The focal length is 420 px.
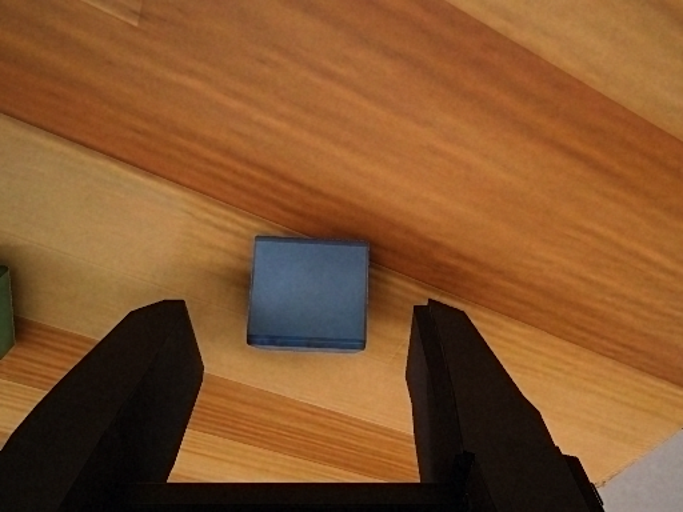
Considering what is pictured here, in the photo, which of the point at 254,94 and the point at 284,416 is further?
the point at 284,416

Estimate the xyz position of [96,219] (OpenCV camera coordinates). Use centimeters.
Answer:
(-6.1, -0.9, 10.4)

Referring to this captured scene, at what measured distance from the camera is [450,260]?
0.11m

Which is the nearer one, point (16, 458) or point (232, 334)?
point (16, 458)

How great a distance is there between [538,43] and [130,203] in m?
0.10

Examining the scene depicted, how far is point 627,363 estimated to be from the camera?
133 mm

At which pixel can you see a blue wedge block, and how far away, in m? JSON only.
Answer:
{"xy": [327, 275], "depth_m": 0.104}

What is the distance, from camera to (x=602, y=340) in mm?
127

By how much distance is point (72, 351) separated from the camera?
0.13m

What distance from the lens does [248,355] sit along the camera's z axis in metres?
0.13

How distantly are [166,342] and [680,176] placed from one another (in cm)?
12.1

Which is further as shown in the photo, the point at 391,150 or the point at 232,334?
the point at 232,334

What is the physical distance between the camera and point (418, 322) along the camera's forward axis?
0.293 feet

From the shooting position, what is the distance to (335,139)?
0.09m

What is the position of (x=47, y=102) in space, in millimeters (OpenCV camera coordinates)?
(-62, -33, 89)

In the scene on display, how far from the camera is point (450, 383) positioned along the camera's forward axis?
7.3 cm

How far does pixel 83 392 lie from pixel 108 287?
0.05 metres

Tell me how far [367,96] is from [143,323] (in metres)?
0.07
